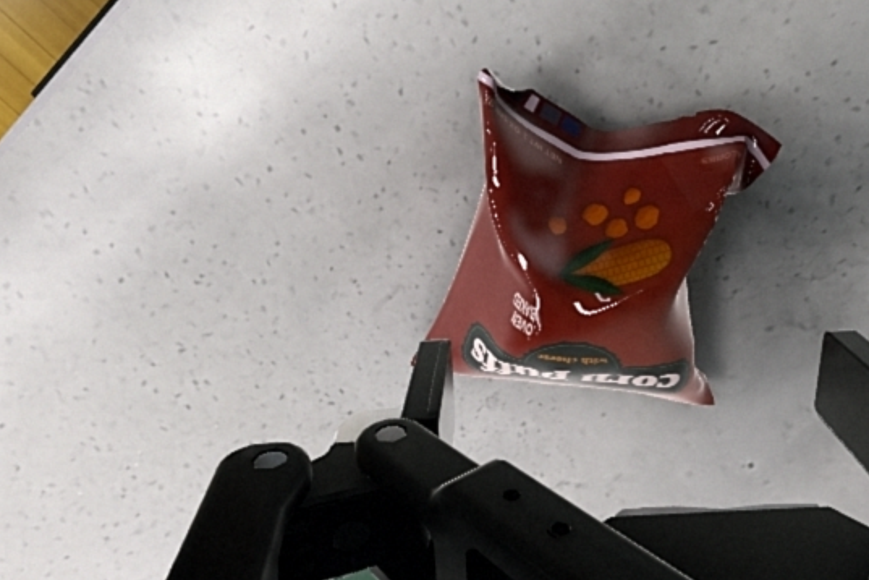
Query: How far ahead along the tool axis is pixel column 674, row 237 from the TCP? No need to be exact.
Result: 7 cm
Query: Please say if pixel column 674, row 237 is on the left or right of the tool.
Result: right
